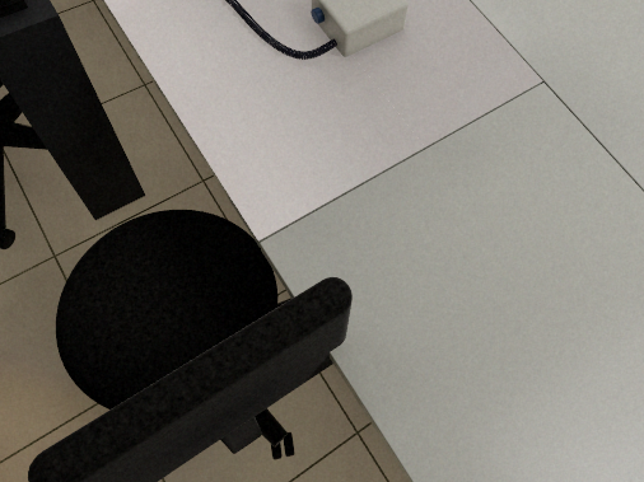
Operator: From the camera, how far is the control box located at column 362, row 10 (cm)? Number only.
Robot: 117.3
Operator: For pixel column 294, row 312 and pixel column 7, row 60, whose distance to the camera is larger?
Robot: pixel column 7, row 60
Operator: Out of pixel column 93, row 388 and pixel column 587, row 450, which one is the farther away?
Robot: pixel column 93, row 388
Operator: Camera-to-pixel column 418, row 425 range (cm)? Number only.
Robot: 98.2
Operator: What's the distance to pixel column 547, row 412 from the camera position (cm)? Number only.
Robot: 98.7
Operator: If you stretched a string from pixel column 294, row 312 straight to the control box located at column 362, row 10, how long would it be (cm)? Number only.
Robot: 60.3
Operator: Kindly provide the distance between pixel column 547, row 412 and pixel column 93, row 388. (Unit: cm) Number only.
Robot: 77.3
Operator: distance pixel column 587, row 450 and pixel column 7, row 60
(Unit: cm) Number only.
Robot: 118.1
